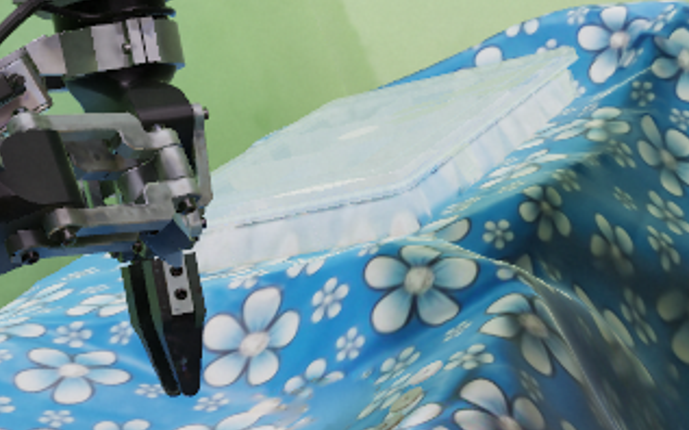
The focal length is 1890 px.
Operator: Distance of the clear plastic compartment box at (x=385, y=192) from the lens, in metres?
Robot: As far as I can tell, the clear plastic compartment box at (x=385, y=192) is 1.034 meters from the camera.
Operator: How far apart are the spot at (x=172, y=209) and the clear plastic compartment box at (x=385, y=192) in real space, point to point, in metres?
Robot: Measured in 3D, the distance from the spot at (x=172, y=209) to the clear plastic compartment box at (x=385, y=192) is 0.489 meters.
Operator: Quick sanity check: the spot at (x=164, y=64) more than 0.4 meters out from the camera? (Y/N)
Robot: Y.
Operator: Compute the depth of the spot at (x=164, y=185) in camera coordinates. Use metres.
Robot: Seen from the camera, the spot at (x=164, y=185) lies at a depth of 0.553 meters.
Operator: Check whether the distance from the camera to the spot at (x=172, y=209) is below 1 meter. (Y/N)
Robot: Y.
Operator: Estimate depth: the spot at (x=135, y=281). Use metres.
Robot: The depth at the spot at (x=135, y=281) is 0.820 meters.
